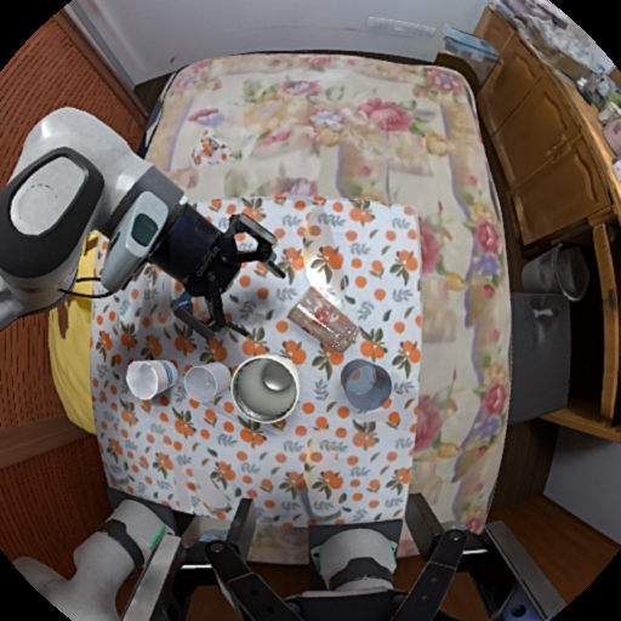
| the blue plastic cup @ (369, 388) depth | 45.0cm |
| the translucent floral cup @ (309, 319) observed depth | 40.6cm |
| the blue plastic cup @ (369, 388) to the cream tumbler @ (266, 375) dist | 18.0cm |
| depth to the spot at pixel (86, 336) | 56.1cm |
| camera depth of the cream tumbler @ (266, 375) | 44.7cm |
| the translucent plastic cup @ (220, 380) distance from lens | 39.8cm |
